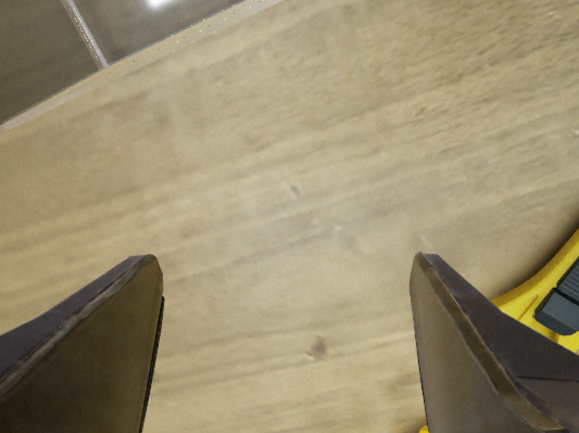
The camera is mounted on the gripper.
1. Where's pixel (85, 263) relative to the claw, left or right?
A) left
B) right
A
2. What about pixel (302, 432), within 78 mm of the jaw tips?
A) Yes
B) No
B
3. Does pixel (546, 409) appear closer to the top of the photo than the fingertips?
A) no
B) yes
A
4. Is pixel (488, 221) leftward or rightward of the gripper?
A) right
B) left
A
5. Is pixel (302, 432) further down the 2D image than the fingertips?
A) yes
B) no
A
